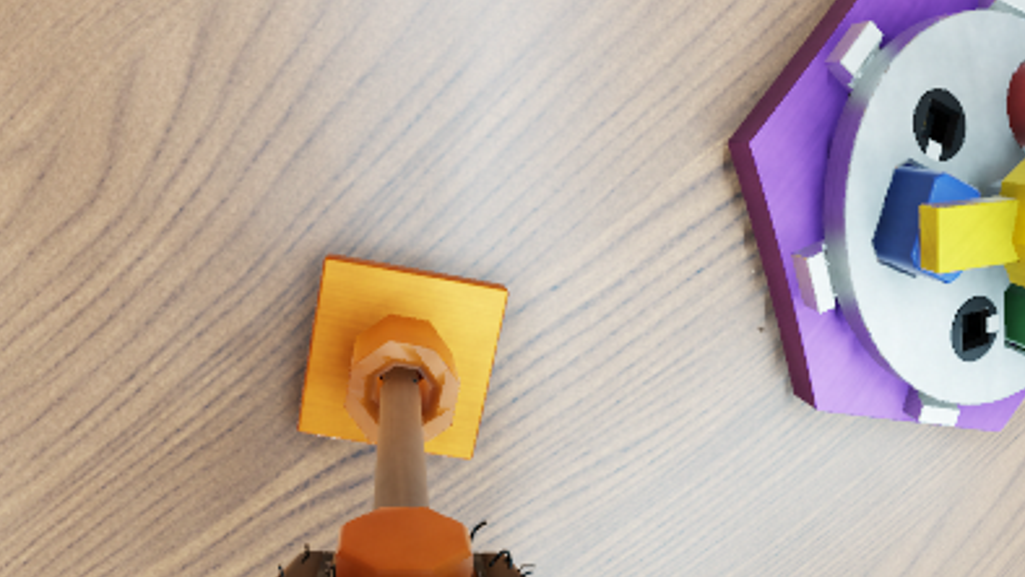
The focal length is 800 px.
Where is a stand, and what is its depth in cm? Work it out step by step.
Position in the image: (401, 302)
Opposite edges: (309, 341), (491, 373)
Apparent size = √((491 − 309)² + (373 − 341)²) = 185 px
Physical size ≈ 5.0 cm
Depth = focal length × physical size / apparent size = 800 × 5.0 / 185 = 21.6 cm
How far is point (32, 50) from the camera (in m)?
0.199
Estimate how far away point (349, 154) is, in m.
0.209
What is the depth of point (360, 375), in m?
0.185
